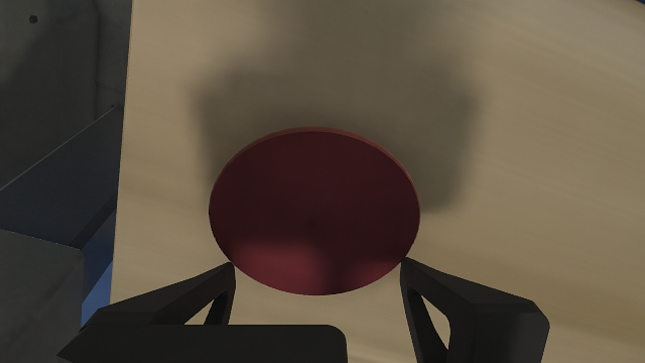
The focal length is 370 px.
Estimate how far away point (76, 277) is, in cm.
37.5
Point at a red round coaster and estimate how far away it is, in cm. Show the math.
Pixel: (329, 202)
Endpoints: (208, 210), (420, 210)
Span in the image = 420 − 208 = 212 px
Physical span ≈ 8.8 cm
Distance = focal length × physical span / span in the image = 370 × 8.8 / 212 = 15.4 cm
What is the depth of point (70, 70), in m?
0.55
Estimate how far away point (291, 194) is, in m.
0.15
